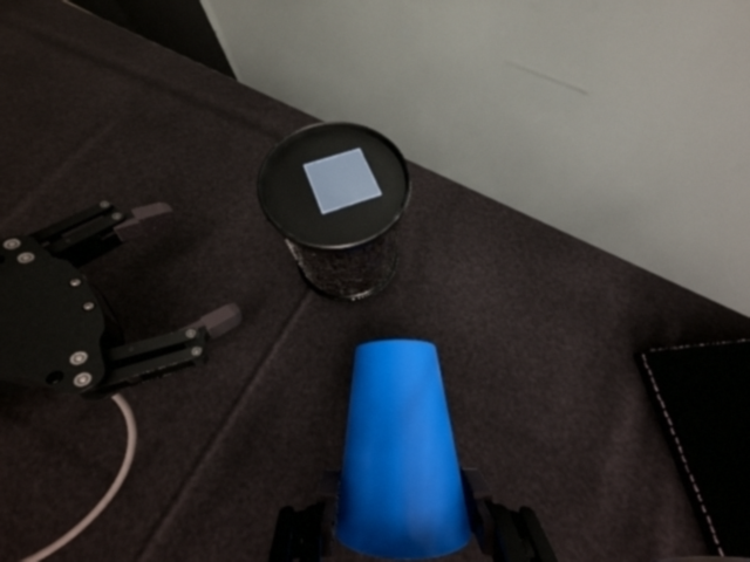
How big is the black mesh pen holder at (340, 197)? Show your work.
Real size ≈ 12.7 cm
Edges: (300, 128), (390, 279)
Size in the image = √((390 − 300)² + (279 − 128)²) = 176 px
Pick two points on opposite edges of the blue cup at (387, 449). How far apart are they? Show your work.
Real size ≈ 5.1 cm
Edges: (344, 449), (454, 449)
Size in the image = 454 − 344 = 110 px
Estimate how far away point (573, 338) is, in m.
0.231
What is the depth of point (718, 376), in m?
0.172
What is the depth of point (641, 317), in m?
0.238
